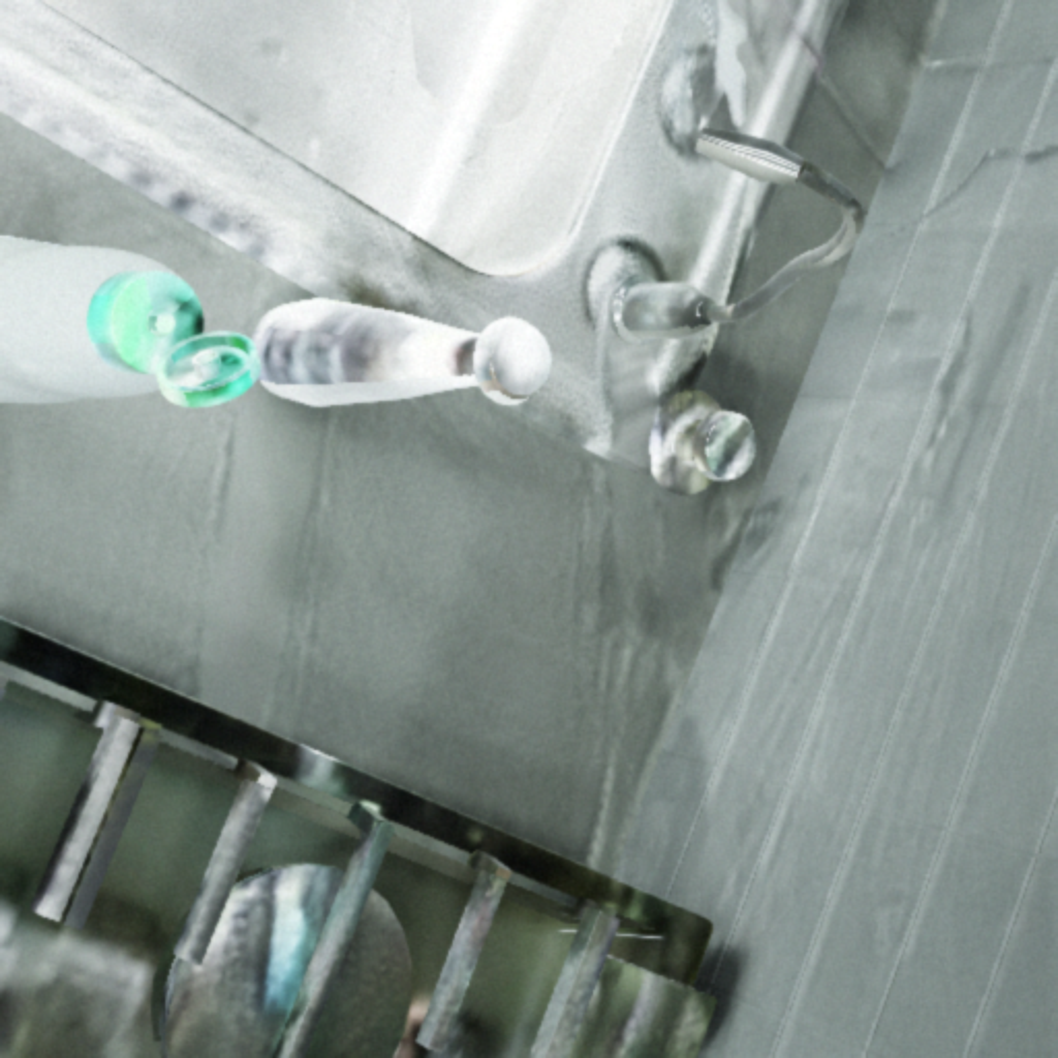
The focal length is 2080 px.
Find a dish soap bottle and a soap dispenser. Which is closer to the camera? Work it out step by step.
Dish soap bottle: pixel (125, 344), depth ≈ 60.2 cm
Soap dispenser: pixel (372, 350), depth ≈ 80.1 cm
Depths: 60.2 < 80.1
Closer: dish soap bottle
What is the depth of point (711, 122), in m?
1.00
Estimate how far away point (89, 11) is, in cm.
95.3
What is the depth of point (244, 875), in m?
0.83
